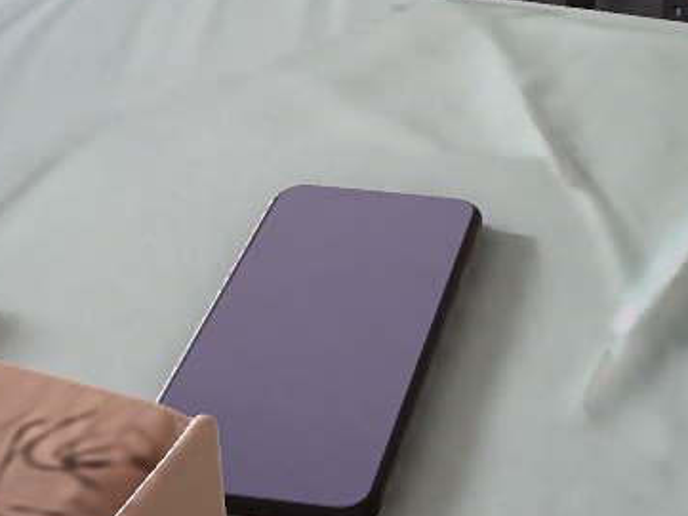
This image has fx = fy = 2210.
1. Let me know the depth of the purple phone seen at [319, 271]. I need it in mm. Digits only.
643
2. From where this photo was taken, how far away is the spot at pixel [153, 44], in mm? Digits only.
792
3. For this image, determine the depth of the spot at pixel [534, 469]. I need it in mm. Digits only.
573
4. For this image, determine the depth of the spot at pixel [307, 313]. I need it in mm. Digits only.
626
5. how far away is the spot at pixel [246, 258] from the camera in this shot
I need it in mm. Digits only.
653
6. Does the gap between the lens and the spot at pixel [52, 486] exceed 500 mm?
no
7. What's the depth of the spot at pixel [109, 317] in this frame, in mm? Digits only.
649
